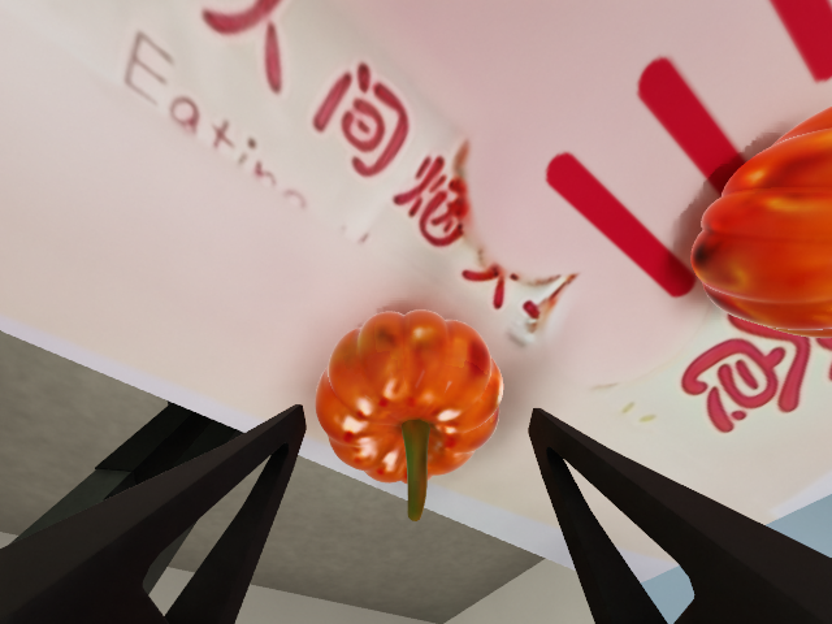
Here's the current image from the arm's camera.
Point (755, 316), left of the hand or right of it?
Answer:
right
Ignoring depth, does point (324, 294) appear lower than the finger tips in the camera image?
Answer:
no
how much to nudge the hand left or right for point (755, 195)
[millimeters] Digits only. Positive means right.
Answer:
126
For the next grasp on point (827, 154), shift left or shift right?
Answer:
right
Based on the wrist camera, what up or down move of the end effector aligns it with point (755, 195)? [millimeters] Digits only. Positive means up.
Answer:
89
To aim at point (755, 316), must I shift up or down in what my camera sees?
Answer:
up
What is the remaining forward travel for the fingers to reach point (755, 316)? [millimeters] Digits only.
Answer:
13
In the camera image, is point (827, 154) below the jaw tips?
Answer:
no
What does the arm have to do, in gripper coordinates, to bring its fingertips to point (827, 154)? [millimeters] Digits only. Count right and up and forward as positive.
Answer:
130, 101, 9
